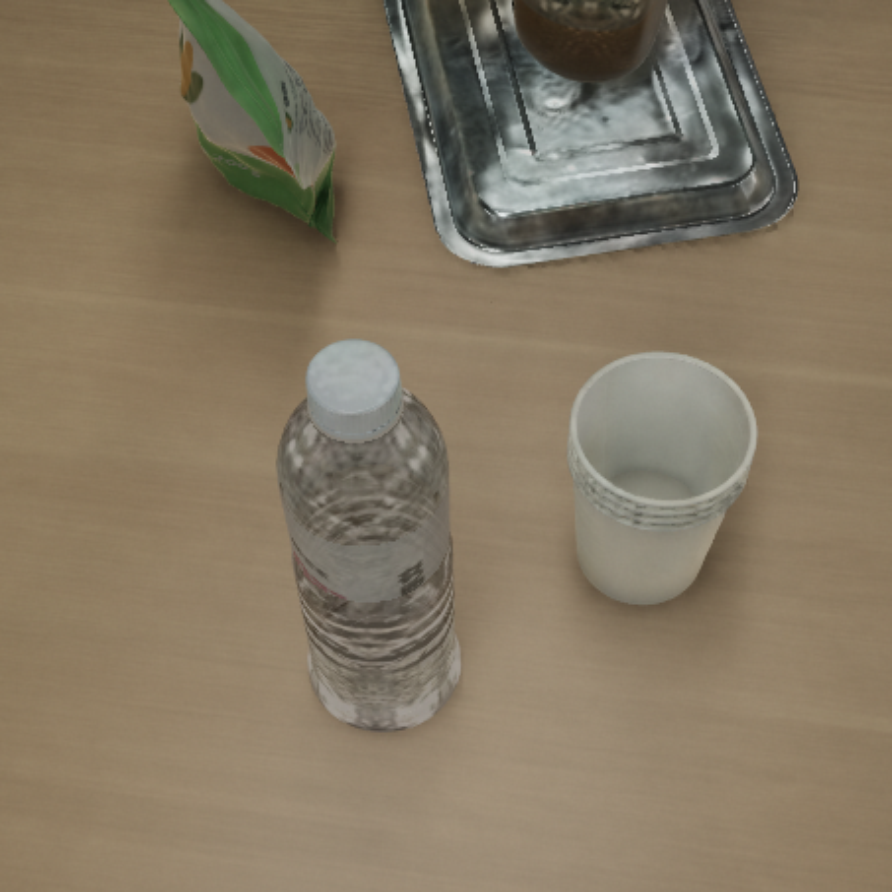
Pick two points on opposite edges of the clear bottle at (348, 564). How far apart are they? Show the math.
True size ≈ 6.0 cm
Edges: (293, 570), (452, 554)
Size in the image = √((452 - 293)² + (570 - 554)²) = 160 px
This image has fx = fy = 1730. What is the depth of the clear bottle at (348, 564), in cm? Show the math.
Depth = focal length × true size / size in the image = 1730 × 6.0 / 160 = 64.9 cm
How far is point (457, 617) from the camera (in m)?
0.760
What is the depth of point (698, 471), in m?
0.753
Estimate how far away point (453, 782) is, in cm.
72.0
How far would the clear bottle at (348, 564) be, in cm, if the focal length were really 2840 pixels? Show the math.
Depth = focal length × true size / size in the image = 2840 × 6.0 / 160 = 106.5 cm
